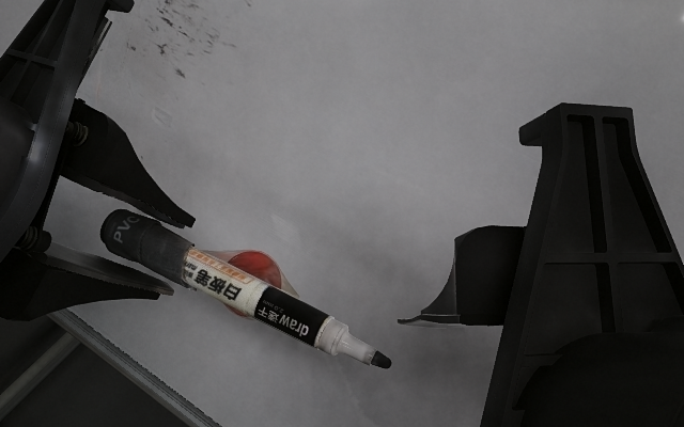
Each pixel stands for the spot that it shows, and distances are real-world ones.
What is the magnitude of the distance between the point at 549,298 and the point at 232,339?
0.29 m

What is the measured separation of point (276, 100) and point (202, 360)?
186mm

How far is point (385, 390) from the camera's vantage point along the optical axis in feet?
1.17

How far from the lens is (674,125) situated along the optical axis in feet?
0.85

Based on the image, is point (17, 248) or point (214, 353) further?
point (214, 353)

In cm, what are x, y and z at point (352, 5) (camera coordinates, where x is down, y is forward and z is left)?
(-10.4, 31.1, -0.5)

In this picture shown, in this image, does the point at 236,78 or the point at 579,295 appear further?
the point at 236,78

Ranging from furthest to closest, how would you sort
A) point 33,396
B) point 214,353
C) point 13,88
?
point 33,396
point 214,353
point 13,88

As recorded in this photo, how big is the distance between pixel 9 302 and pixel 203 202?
7.08 inches

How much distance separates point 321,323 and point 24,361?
1.08 metres

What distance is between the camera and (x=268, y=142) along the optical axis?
353 mm

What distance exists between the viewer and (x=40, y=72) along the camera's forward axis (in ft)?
0.70

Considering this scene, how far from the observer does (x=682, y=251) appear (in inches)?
10.62

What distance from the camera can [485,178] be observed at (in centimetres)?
30.1

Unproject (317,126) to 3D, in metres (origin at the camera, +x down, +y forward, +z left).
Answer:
(-0.047, 0.336, 0.013)

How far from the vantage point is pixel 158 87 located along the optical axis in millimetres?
379

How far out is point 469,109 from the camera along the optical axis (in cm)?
29.7
